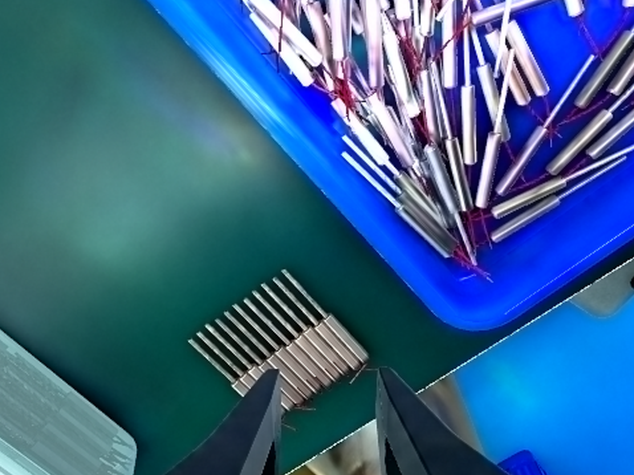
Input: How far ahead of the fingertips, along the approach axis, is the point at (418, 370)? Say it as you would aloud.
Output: Thirteen centimetres.
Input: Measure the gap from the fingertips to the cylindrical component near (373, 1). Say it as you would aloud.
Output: Fourteen centimetres.
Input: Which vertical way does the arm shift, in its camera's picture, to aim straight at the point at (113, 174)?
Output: Up.
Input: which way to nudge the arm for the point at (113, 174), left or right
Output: Left.
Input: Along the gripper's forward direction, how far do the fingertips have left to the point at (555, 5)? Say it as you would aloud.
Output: Thirteen centimetres.
